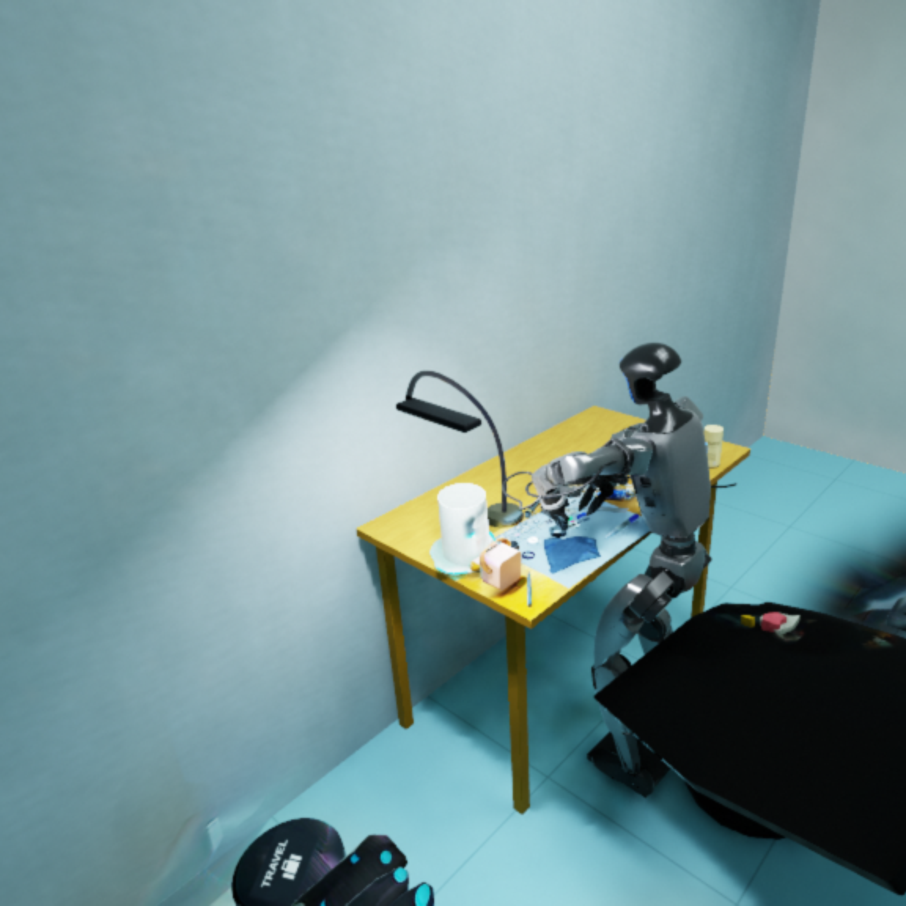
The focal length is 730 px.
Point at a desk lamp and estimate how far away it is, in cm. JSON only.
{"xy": [436, 411], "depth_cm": 144.4}
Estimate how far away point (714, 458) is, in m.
2.264
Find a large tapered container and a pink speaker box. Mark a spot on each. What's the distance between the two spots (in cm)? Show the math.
Large tapered container: pixel (460, 505), depth ≈ 187.5 cm
Pink speaker box: pixel (494, 565), depth ≈ 170.8 cm
Offset across the image ≈ 15.9 cm
Depth offset = 187.5 − 170.8 = 16.7 cm
Total distance = √(offset across the image² + depth offset²) = √(15.9² + 16.7²) = 23.1 cm
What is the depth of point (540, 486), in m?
1.747
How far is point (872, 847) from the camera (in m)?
1.452
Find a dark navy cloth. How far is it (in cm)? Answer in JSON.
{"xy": [554, 551], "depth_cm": 187.5}
